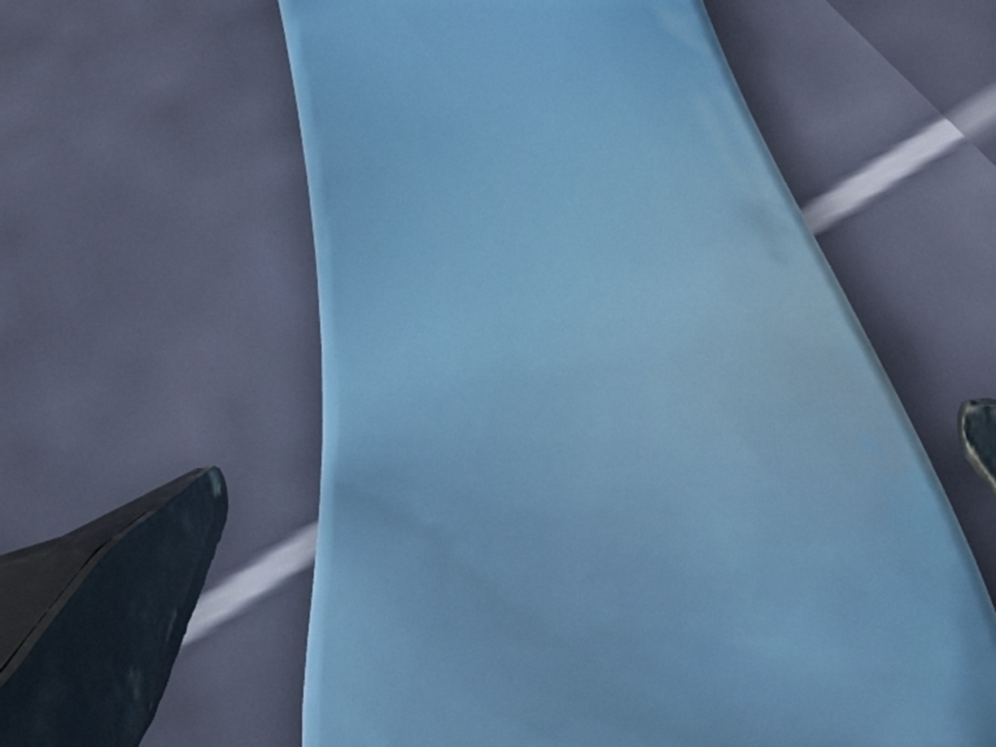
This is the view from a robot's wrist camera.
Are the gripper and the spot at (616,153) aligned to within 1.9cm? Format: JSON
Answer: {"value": false}
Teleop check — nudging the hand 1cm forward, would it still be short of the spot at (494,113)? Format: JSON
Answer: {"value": true}
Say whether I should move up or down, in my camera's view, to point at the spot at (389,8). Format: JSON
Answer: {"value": "up"}
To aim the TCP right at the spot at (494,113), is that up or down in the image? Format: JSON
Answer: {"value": "up"}
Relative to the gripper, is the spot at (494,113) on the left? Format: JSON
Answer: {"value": true}
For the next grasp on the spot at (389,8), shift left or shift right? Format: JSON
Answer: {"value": "left"}
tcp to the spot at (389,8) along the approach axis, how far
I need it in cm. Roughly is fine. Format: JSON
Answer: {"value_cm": 5}
